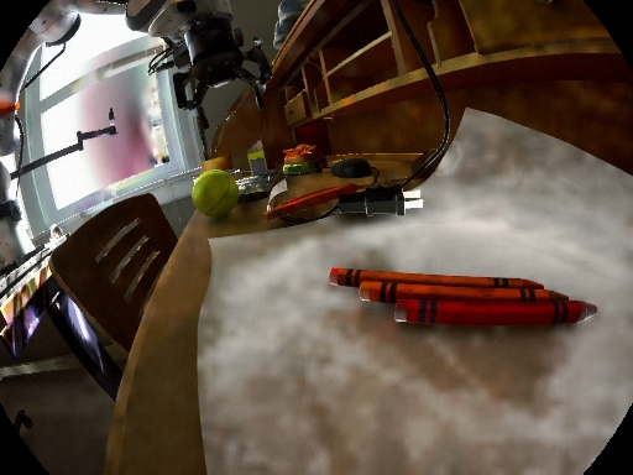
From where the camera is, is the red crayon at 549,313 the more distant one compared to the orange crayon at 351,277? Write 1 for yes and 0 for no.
0

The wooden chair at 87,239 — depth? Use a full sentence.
The range from the camera to the wooden chair at 87,239 is 260 mm.

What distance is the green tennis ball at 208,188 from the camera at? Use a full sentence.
The depth of the green tennis ball at 208,188 is 267 mm.

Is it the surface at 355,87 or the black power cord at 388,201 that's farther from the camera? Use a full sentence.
Of the surface at 355,87 and the black power cord at 388,201, the one with the larger depth is the surface at 355,87.

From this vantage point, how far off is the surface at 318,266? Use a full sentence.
Along the camera's viewing axis, the surface at 318,266 is 130 mm out.

